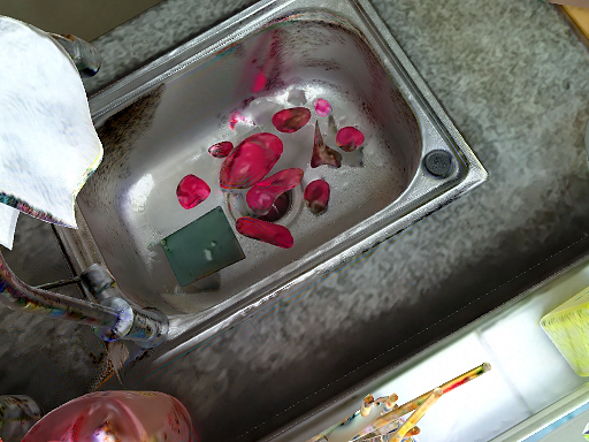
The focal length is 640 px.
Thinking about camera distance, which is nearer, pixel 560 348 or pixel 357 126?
pixel 560 348

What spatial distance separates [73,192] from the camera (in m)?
0.48

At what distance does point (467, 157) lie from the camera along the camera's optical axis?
735mm

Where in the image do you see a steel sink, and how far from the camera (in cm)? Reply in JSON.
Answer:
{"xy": [115, 225], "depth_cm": 88.0}

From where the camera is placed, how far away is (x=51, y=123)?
0.45 metres

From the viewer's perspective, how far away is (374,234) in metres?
0.73

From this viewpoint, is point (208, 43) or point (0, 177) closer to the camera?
point (0, 177)

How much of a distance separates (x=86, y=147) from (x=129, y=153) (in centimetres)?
43.1

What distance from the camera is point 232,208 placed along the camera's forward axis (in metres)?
0.94

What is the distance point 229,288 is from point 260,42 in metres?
0.34

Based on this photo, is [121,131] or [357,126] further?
[357,126]

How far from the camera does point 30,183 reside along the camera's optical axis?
0.43m

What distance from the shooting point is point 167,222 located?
3.071ft

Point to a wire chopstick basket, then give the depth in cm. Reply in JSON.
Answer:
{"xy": [406, 432], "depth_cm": 38.3}

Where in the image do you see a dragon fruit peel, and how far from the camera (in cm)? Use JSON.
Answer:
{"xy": [222, 146], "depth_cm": 94.8}

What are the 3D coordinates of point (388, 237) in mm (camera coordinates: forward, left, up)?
(725, -107, -19)

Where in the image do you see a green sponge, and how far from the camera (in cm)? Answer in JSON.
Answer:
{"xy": [204, 249], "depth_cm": 90.8}

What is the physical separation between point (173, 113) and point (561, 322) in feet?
1.91

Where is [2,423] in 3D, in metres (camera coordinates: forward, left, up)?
(0.637, 0.292, -0.202)

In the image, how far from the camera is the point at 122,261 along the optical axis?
824 millimetres

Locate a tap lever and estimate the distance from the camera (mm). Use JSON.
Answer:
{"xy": [93, 274], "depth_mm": 669}

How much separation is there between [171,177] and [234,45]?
234 millimetres

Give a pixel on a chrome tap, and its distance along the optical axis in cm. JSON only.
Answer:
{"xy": [115, 310], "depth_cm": 62.5}
